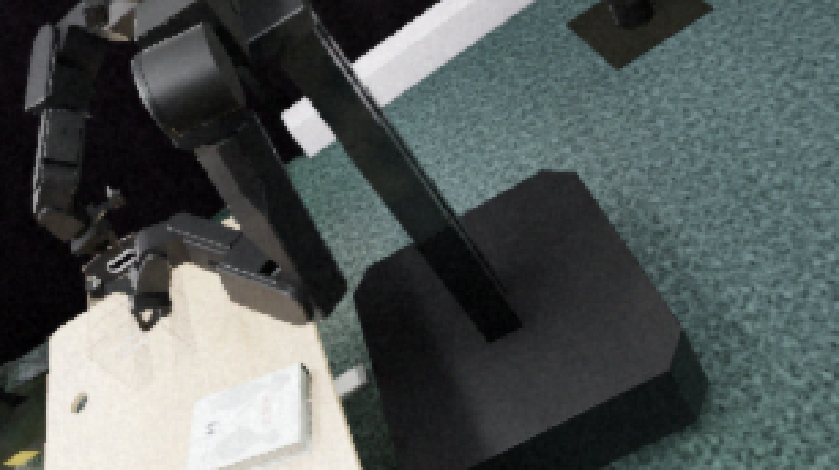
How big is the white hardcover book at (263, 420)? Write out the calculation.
Physical size ≈ 22.1 cm
Opposite edges: (188, 446), (311, 405)
Size in the image = √((311 − 188)² + (446 − 405)²) = 130 px
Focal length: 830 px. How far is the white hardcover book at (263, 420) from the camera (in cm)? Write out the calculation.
Distance from the camera = focal length × physical size ÷ size in the image = 830 × 22.1 ÷ 130 = 141.1 cm
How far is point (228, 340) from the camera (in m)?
1.55
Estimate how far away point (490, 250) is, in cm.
189.1
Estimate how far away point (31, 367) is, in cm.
295.7
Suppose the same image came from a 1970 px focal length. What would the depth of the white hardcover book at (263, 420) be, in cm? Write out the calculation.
Distance from the camera = focal length × physical size ÷ size in the image = 1970 × 22.1 ÷ 130 = 334.9 cm
